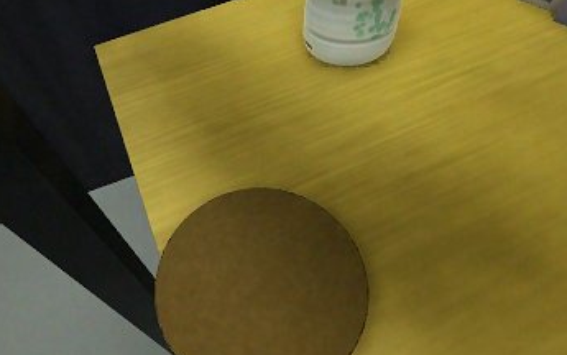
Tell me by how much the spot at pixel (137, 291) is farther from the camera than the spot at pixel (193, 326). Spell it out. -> two hundred seventy millimetres
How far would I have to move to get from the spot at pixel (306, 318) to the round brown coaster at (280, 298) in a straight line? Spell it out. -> thirteen millimetres
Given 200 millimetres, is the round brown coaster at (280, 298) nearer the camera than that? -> yes
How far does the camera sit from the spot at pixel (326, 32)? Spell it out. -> two hundred forty millimetres
